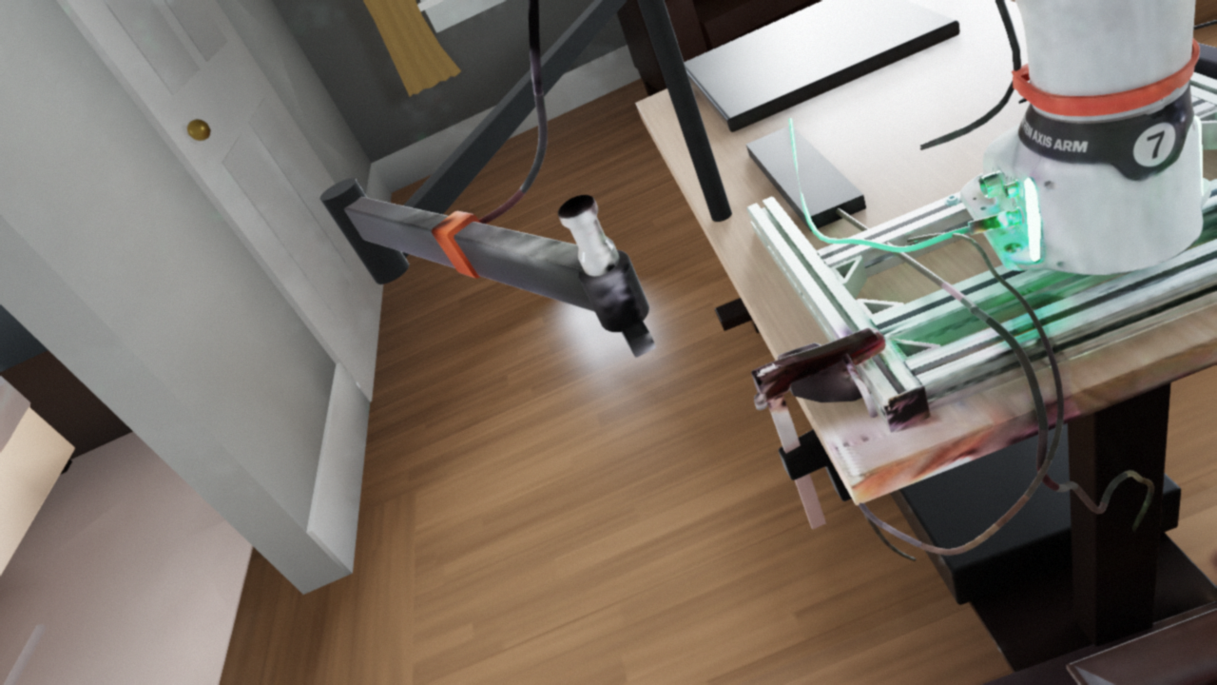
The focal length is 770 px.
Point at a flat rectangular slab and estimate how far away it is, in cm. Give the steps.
Pixel: (833, 29)
Edge pixels: (703, 98), (921, 4)
Apparent size = sqrt((921 - 703)^2 + (98 - 4)^2) = 237 px
Physical size ≈ 40.4 cm
Distance = focal length * physical size / apparent size = 770 * 40.4 / 237 = 131.3 cm
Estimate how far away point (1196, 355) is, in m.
0.661
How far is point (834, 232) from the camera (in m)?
0.972
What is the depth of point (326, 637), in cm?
175.4
